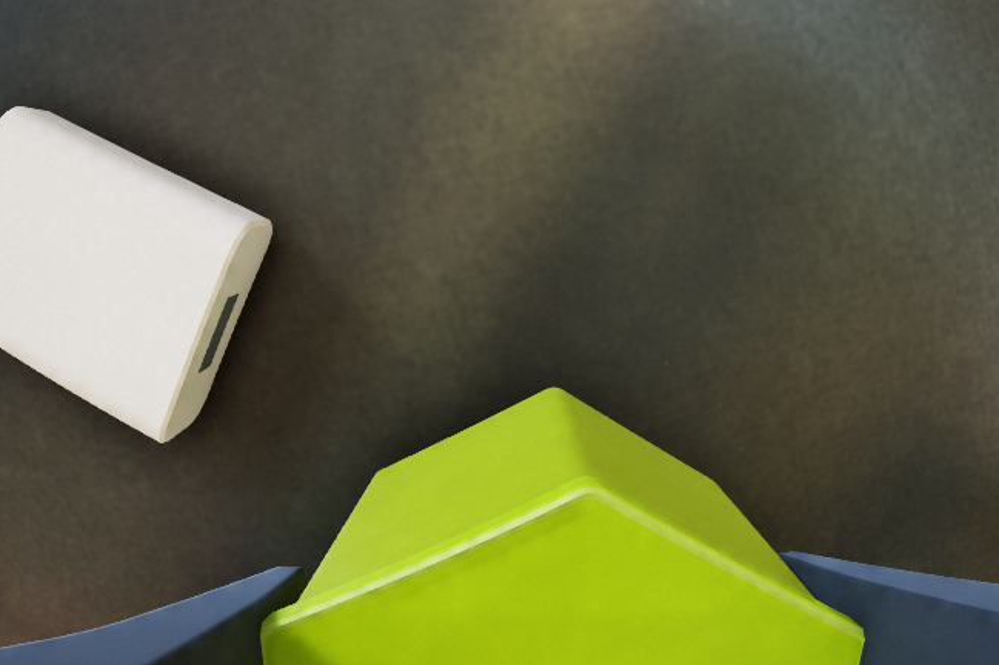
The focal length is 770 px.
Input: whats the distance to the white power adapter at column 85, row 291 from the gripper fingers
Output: About 7.5 centimeters
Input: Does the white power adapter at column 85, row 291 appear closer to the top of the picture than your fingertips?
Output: Yes
